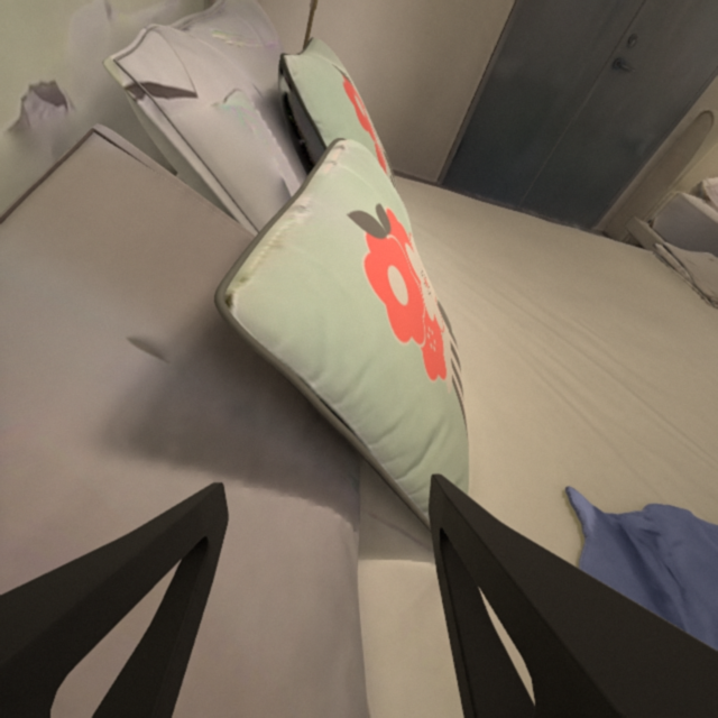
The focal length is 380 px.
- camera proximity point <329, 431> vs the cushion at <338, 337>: the cushion at <338, 337>
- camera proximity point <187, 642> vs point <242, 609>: point <187, 642>
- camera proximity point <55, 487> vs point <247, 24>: point <55, 487>
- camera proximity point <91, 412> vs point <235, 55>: point <91, 412>
